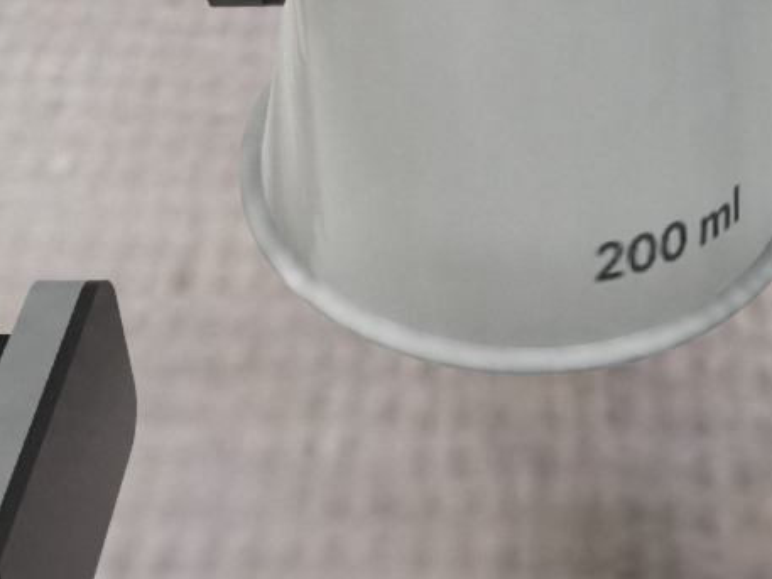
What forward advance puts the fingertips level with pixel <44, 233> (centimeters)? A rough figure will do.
14
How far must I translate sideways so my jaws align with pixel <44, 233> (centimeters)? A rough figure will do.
left 11
